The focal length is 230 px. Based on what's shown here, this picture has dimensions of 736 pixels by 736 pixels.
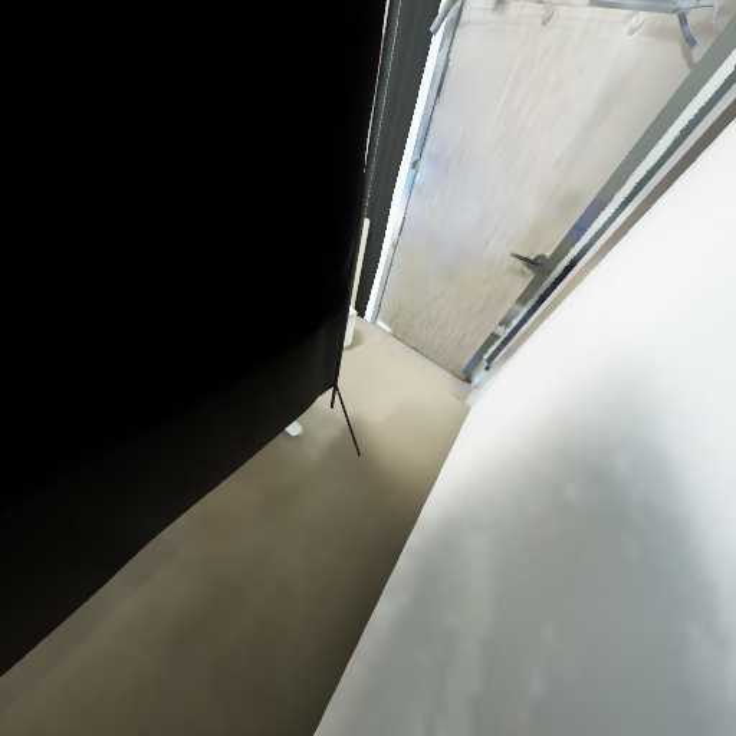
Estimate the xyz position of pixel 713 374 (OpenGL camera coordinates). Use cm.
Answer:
(47.5, -0.9, -31.1)

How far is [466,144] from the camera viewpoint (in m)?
1.171

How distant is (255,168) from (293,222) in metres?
0.116

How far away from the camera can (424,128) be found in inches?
48.03

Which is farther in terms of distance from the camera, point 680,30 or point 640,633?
point 680,30

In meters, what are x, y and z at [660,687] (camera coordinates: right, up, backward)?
(0.248, -0.271, -0.192)

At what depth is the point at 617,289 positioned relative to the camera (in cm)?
74.4

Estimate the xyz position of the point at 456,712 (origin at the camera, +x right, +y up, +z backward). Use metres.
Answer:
(0.132, -0.513, -0.337)

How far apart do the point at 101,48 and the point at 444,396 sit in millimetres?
1816

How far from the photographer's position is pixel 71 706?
0.648 metres

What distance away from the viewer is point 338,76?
1.329 feet

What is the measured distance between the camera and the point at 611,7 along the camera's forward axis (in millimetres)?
755

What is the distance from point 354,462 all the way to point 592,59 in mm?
1969

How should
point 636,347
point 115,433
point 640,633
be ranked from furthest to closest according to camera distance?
point 636,347, point 115,433, point 640,633

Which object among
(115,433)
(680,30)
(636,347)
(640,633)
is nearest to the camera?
(640,633)

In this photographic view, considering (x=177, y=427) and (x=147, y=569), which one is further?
(x=147, y=569)

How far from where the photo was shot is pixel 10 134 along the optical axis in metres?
0.198

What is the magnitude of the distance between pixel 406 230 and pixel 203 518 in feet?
6.447

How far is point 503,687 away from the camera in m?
0.300

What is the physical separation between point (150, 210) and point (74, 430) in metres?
0.364

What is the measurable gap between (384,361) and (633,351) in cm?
143.9

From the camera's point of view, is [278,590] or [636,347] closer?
[636,347]

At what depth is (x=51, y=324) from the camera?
28.1cm
